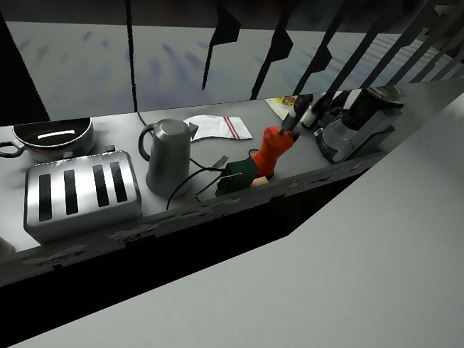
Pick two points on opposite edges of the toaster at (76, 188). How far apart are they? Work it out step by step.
True size ≈ 24.0 cm
Opposite edges: (66, 152), (88, 232)
Size in pixels = √((88 - 66)² + (232 - 152)²) = 83 px
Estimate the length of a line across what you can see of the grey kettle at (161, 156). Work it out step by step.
True size ≈ 17.9 cm
Opposite edges: (139, 152), (189, 161)
Size in pixels = √((189 - 139)² + (161 - 152)²) = 51 px
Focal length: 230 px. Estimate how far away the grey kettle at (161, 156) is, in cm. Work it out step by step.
Depth = focal length × true size / size in pixels = 230 × 17.9 / 51 = 80.7 cm
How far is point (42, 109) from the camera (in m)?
0.281
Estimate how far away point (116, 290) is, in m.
1.213
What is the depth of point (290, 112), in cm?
112.9
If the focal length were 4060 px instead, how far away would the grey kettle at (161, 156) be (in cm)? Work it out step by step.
Depth = focal length × true size / size in pixels = 4060 × 17.9 / 51 = 1425.0 cm
